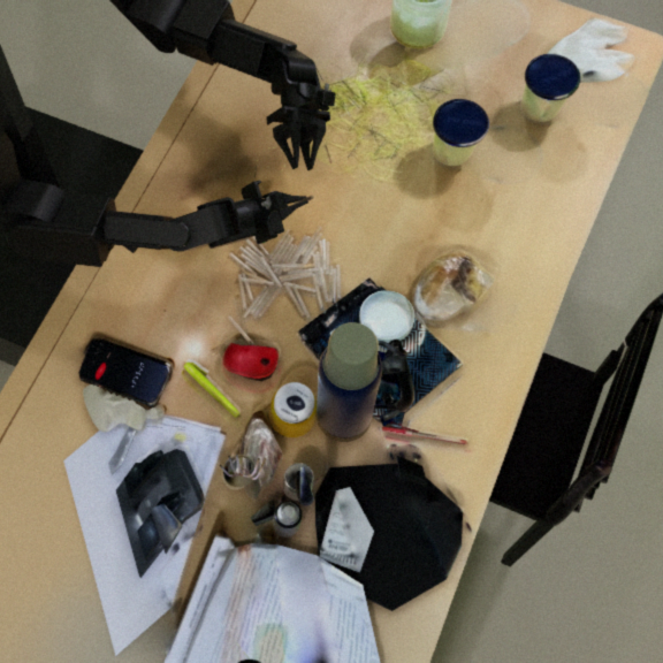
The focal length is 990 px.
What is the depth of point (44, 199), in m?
1.71
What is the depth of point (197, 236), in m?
1.67
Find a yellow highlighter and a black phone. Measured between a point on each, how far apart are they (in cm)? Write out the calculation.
Yellow highlighter: pixel (191, 368), depth ~ 175.6 cm
Black phone: pixel (120, 372), depth ~ 176.2 cm
Gap across the image ~ 12.8 cm
Depth gap = 176.2 - 175.6 = 0.6 cm
Total distance = sqrt(gap across the image**2 + depth gap**2) = sqrt(12.8**2 + 0.6**2) = 12.8 cm
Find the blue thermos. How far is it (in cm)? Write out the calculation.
Pixel: (348, 413)
Edges: (317, 396), (413, 385)
Span in pixels = sqrt((413 - 317)**2 + (396 - 385)**2) = 97 px
Real span ~ 15.3 cm
Distance = focal length * real span / span in pixels = 990 * 15.3 / 97 = 156.2 cm
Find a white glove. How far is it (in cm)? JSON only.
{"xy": [585, 40], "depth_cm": 202.8}
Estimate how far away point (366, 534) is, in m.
1.62
